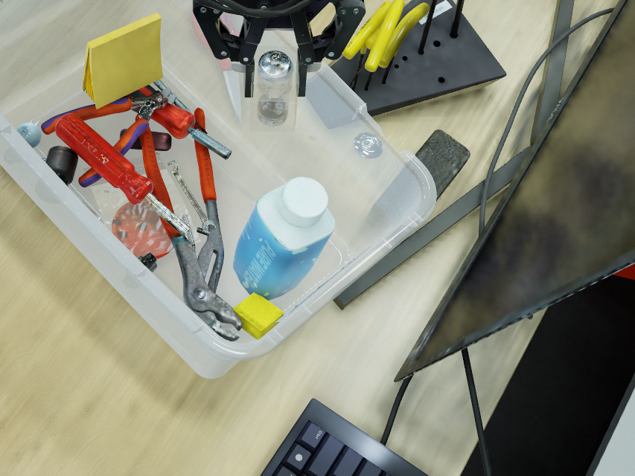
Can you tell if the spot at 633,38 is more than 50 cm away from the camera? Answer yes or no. Yes
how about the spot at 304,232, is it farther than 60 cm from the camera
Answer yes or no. Yes
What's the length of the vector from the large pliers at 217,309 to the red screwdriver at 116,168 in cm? About 15.8 cm
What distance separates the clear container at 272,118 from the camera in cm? About 111.0 cm
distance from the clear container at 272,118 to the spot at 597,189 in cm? About 28.5 cm
